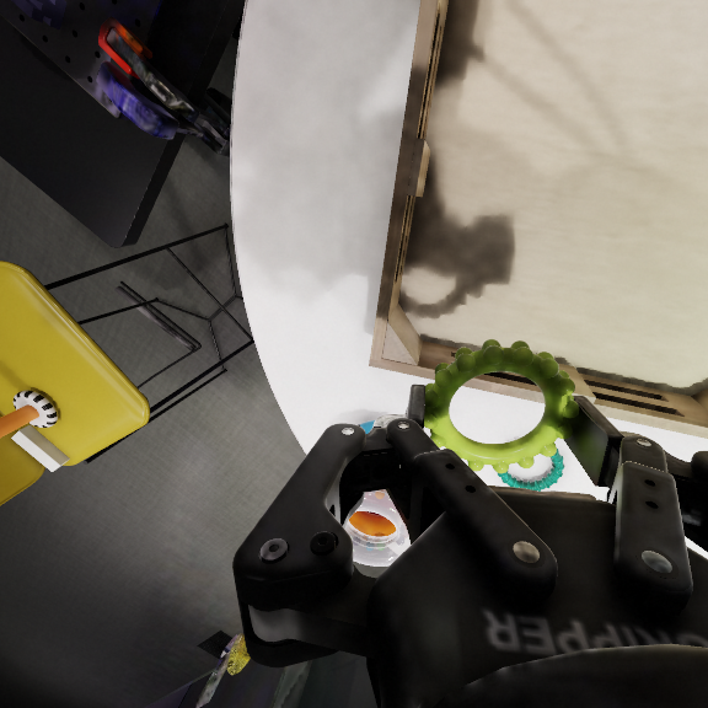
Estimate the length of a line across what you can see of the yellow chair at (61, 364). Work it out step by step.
Real span: about 48.2 cm
Endpoints: (2, 260), (109, 449)
Span in pixels = sqrt((109 - 2)^2 + (449 - 260)^2) = 217 px
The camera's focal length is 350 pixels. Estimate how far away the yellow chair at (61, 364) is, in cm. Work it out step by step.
Distance = focal length * real span / span in pixels = 350 * 48.2 / 217 = 77.7 cm
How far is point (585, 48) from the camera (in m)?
0.213
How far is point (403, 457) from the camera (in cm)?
10.8
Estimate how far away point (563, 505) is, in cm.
8.9
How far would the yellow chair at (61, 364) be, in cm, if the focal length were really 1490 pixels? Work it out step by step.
Distance = focal length * real span / span in pixels = 1490 * 48.2 / 217 = 331.0 cm
